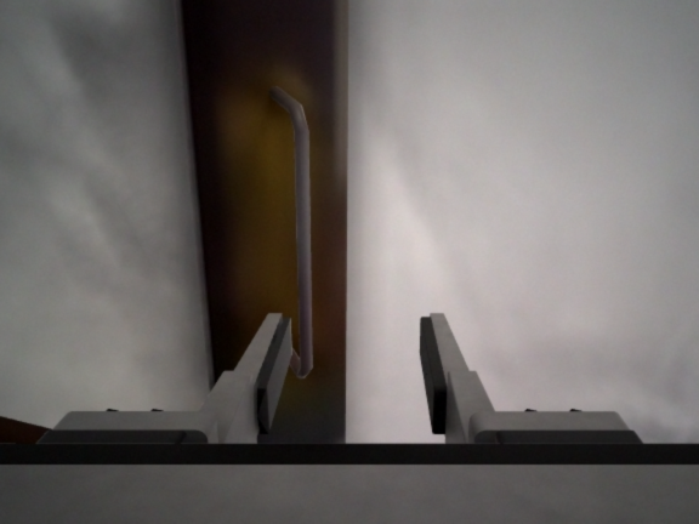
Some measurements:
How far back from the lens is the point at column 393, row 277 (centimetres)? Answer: Roughly 29.5 centimetres
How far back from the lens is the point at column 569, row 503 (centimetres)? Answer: Roughly 8.0 centimetres
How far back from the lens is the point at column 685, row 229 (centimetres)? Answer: Roughly 35.4 centimetres
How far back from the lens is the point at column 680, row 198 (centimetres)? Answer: Roughly 34.3 centimetres
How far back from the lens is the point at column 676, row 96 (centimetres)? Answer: Roughly 31.5 centimetres
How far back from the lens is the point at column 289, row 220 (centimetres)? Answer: Roughly 24.1 centimetres
